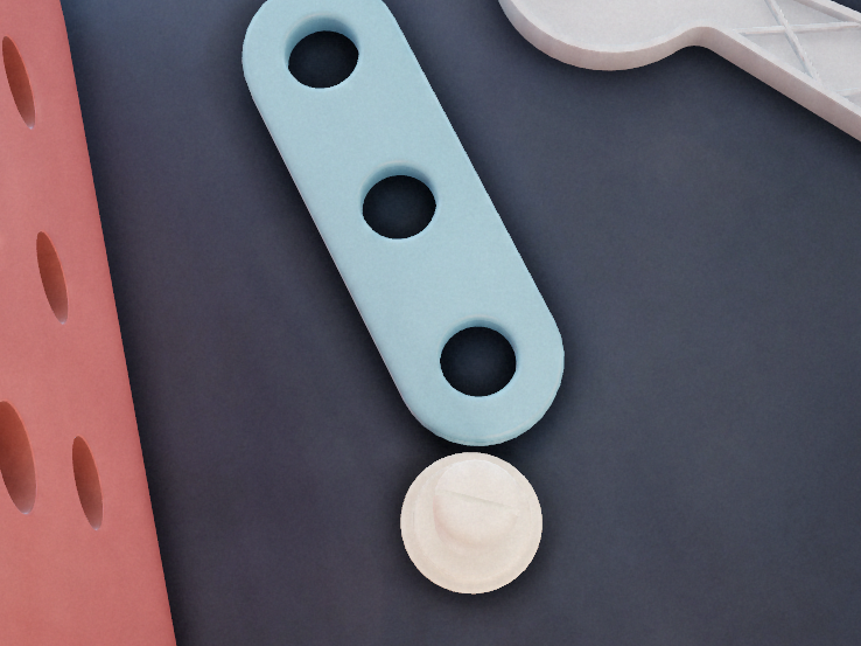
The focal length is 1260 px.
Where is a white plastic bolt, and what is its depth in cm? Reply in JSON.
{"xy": [453, 513], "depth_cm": 19.4}
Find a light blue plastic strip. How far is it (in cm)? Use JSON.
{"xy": [420, 299], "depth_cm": 24.3}
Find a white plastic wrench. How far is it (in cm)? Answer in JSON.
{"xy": [609, 2], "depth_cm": 25.0}
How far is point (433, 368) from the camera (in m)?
0.241
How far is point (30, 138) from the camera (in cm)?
21.3
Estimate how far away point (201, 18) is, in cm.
26.4
